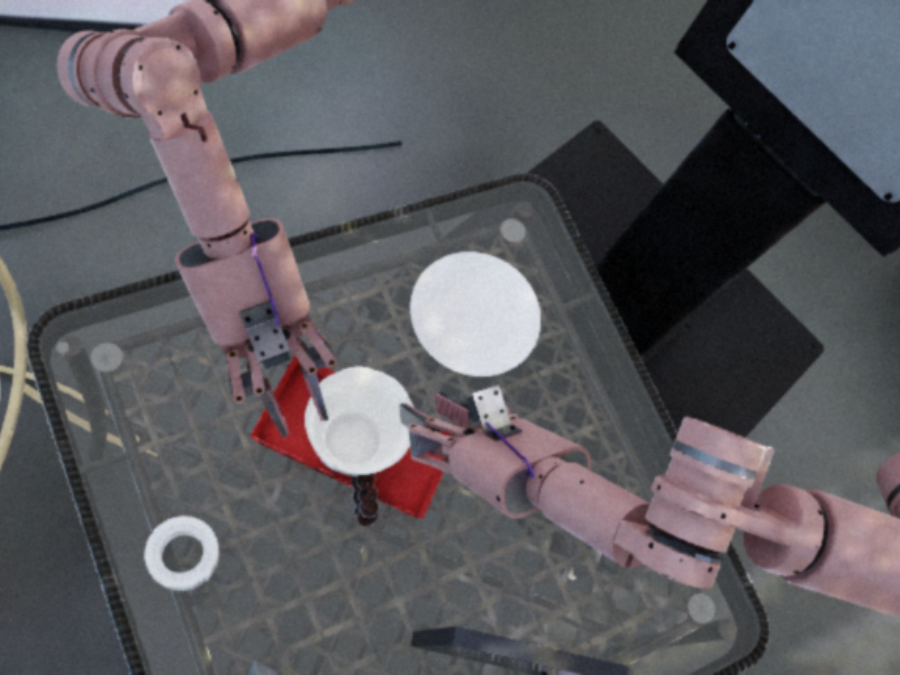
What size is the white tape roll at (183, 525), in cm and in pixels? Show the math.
Actual size: about 7.0 cm
Edges: (182, 515), (182, 590)
Apparent size = 590 - 515 = 75 px
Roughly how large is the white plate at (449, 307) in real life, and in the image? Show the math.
Actual size: about 15.3 cm
Edges: (410, 314), (540, 314)
Apparent size = 540 - 410 = 130 px
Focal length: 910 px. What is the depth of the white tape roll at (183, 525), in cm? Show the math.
Distance from the camera = focal length * actual size / apparent size = 910 * 7.0 / 75 = 84.9 cm
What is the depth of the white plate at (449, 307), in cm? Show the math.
Distance from the camera = focal length * actual size / apparent size = 910 * 15.3 / 130 = 107.1 cm
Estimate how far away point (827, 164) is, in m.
0.86
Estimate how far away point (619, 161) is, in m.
1.60
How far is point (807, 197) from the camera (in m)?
0.92
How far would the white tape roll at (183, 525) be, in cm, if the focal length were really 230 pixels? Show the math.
Distance from the camera = focal length * actual size / apparent size = 230 * 7.0 / 75 = 21.5 cm
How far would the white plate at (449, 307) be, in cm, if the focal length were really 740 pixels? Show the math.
Distance from the camera = focal length * actual size / apparent size = 740 * 15.3 / 130 = 87.1 cm
